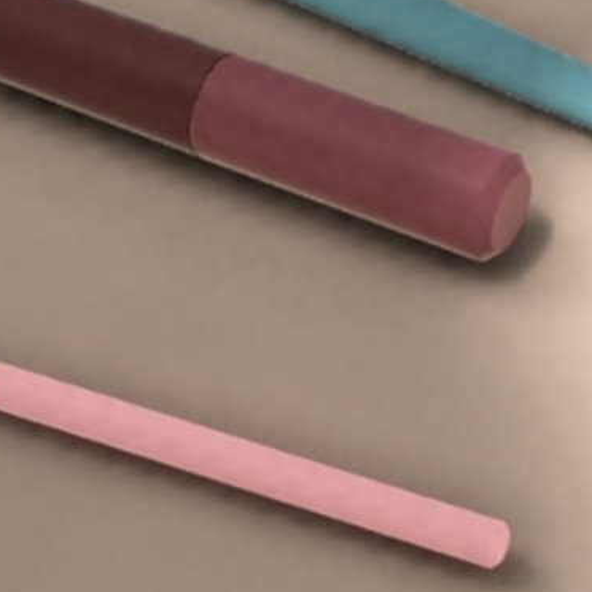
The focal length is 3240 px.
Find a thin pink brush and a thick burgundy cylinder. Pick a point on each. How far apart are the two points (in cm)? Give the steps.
Thin pink brush: pixel (389, 514), depth ≈ 36.7 cm
Thick burgundy cylinder: pixel (250, 128), depth ≈ 40.3 cm
Difference in the image plane ≈ 4.8 cm
Depth difference = 40.3 - 36.7 = 3.6 cm
Total distance = √(difference in the image plane² + depth difference²) = √(4.8² + 3.6²) = 6.0 cm
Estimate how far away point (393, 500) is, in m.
0.367
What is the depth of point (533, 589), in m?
0.365
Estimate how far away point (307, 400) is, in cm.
38.7
